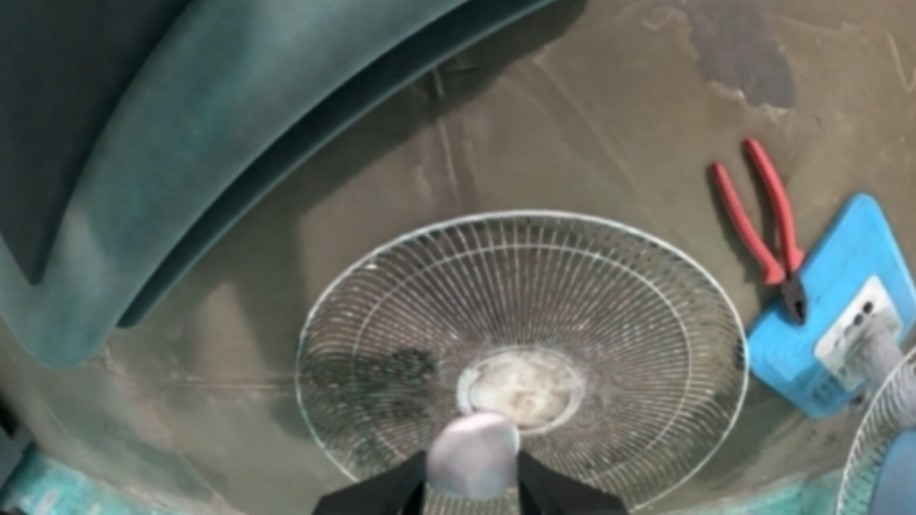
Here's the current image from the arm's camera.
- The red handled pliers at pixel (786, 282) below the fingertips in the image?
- No.
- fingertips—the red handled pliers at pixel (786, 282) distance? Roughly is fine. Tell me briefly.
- Around 0.31 m to the red handled pliers.
